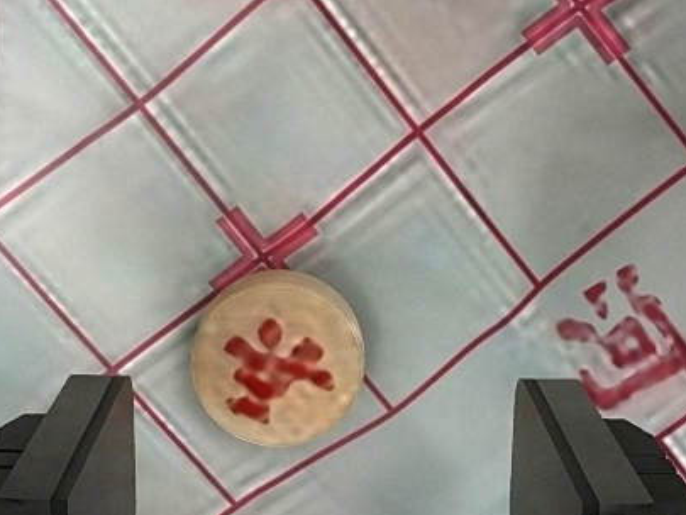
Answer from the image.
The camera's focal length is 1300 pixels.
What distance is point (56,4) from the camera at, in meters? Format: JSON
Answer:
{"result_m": 0.180}
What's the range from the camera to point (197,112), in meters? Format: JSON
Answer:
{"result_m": 0.184}
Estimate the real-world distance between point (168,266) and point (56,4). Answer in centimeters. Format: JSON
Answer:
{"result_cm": 4.1}
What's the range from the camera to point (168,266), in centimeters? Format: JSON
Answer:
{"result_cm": 18.9}
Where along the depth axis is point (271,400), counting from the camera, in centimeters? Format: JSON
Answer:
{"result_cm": 18.5}
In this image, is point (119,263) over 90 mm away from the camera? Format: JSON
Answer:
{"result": true}
